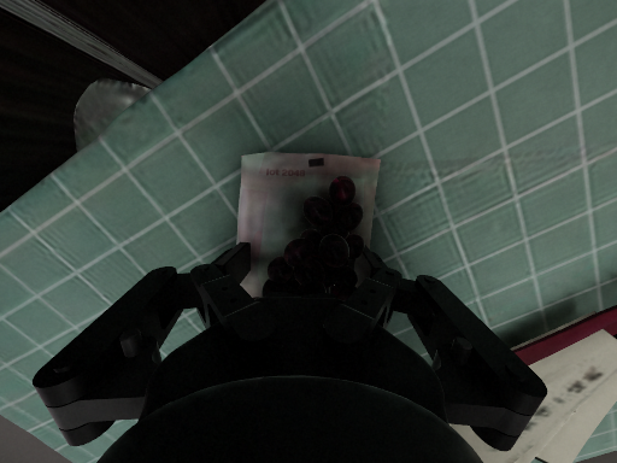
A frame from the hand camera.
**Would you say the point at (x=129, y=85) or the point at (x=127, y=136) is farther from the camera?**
The point at (x=129, y=85)

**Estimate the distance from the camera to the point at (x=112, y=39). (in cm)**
36.1 centimeters

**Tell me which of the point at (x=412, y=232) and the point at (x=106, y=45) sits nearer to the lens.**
The point at (x=412, y=232)

